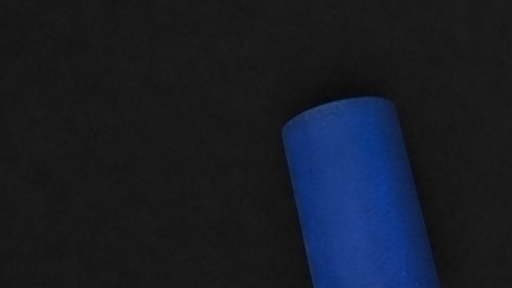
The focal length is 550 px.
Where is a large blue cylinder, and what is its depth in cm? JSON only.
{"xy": [346, 209], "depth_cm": 13.6}
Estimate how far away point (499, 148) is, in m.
0.169
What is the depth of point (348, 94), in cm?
17.5
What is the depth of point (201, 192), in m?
0.172
